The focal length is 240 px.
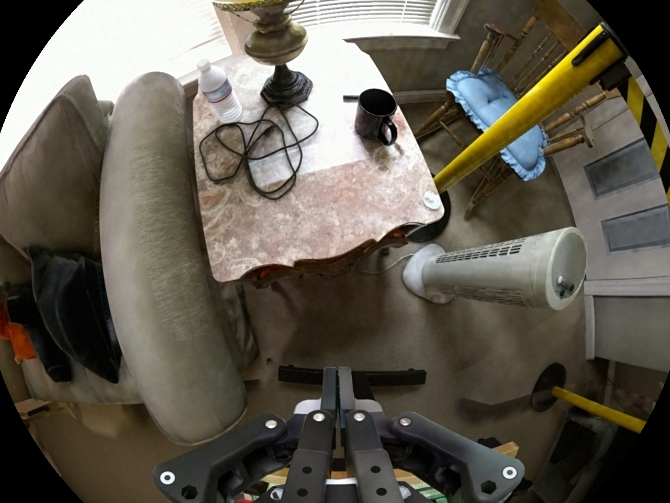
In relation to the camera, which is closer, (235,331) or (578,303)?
(235,331)

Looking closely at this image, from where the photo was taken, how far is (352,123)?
1.728 feet

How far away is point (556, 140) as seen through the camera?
623 mm

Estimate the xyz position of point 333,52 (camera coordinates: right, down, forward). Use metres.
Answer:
(-0.005, -0.586, 0.556)

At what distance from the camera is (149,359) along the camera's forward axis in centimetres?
31.4

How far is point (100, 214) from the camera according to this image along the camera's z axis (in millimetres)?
344

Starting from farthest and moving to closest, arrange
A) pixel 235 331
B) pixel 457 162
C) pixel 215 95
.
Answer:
pixel 235 331
pixel 457 162
pixel 215 95

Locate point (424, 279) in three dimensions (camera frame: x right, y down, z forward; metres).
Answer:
(0.360, 0.113, 0.939)

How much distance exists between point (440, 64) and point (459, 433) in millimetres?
1895

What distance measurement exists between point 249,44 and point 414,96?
104.1 cm

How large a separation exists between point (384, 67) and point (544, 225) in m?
1.260

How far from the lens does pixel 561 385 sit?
0.934m

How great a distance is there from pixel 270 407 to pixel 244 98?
1220 millimetres

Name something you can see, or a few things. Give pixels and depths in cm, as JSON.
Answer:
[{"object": "wooden chair", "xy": [484, 51], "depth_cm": 54.6}, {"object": "electrical cord", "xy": [246, 162], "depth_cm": 50.3}, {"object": "yellow barricade post", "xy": [519, 115], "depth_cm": 34.4}, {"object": "tower fan", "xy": [529, 274], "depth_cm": 37.9}, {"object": "black mug", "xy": [374, 117], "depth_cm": 43.0}]

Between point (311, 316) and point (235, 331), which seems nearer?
point (235, 331)

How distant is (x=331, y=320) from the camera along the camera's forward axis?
40.02 inches

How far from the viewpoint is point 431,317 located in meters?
1.028

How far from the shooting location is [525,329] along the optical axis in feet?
3.378
